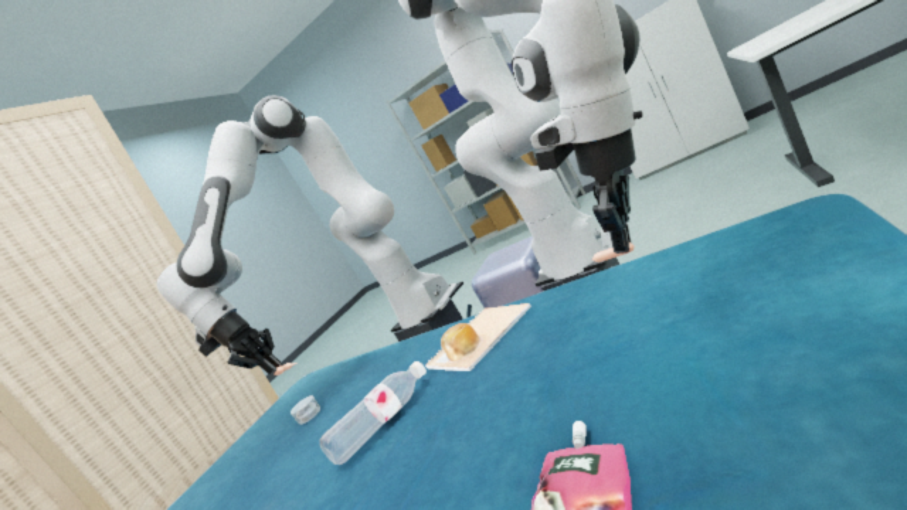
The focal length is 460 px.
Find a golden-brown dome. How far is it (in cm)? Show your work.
Position in the image: (462, 335)
Edges: (446, 355), (473, 328)
Size in the image = sqrt((473 - 446)^2 + (355 - 328)^2) = 38 px
Real size ≈ 7.5 cm
Depth = focal length * real size / size in the image = 460 * 7.5 / 38 = 90.8 cm
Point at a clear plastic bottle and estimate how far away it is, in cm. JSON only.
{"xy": [347, 444], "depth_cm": 77.8}
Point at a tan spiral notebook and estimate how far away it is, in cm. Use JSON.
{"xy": [492, 325], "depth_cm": 97.4}
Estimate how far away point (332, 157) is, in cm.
120.4
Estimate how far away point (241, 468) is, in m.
1.025
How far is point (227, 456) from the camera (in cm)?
114.1
